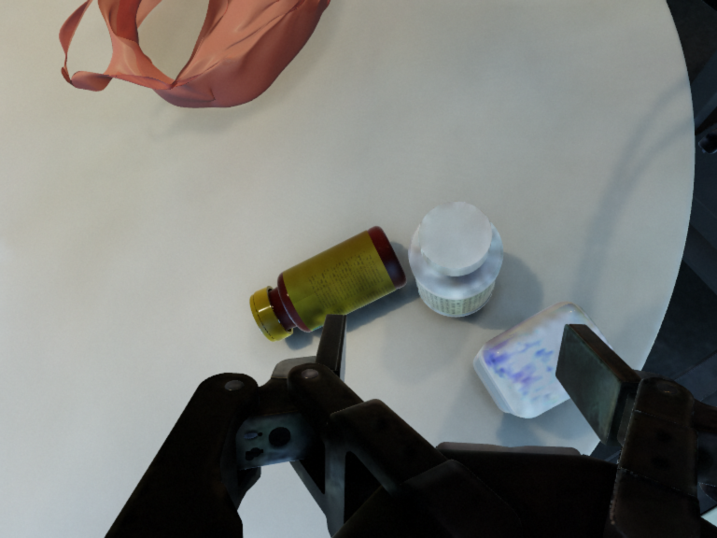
Tell me how far into the scene the red plastic bag near (245, 63) sits, measured from the camera. Roughly is fine. Say it as you would aloud.
Answer: thirty-eight centimetres
I want to know how far point (546, 448) is from the camera. Roughly is fine. Say it as you would aloud.
Answer: ten centimetres
Taking 20 centimetres as the threshold, is the bottle near (314, 285) beyond it from the camera?
Answer: yes
Identify whichever of point (277, 419) and point (523, 172) lies farther from the camera.
Answer: point (523, 172)
